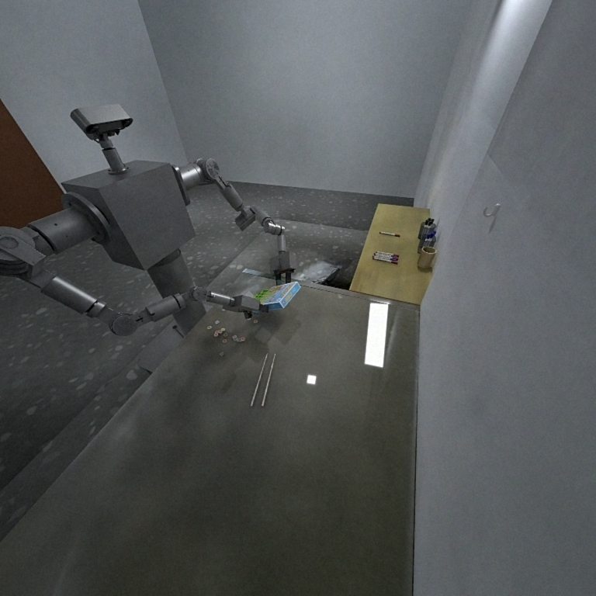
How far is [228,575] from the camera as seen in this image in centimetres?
55.8

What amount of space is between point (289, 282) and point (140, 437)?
2.669ft

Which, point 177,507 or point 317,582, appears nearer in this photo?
point 317,582

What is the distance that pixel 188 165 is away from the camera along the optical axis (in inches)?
40.50

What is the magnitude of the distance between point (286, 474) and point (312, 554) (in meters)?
0.172

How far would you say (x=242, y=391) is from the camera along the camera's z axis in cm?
88.5

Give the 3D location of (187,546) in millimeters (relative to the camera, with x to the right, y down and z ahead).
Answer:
(-274, 617, 594)

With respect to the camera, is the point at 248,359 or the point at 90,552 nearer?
the point at 90,552

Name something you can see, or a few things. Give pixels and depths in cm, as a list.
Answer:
- colourful game box (281, 295): 106.0 cm

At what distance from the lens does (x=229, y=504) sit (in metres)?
0.651

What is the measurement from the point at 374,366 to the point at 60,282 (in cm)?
106.6

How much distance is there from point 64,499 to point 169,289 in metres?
0.721

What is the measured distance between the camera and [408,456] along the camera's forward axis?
71.6cm

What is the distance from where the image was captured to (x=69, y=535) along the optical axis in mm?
617

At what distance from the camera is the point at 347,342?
102.9 centimetres

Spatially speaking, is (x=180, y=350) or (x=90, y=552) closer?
(x=90, y=552)

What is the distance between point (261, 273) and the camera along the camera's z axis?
141.3 cm

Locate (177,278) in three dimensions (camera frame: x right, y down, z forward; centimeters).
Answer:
(-52.7, -8.3, 104.5)
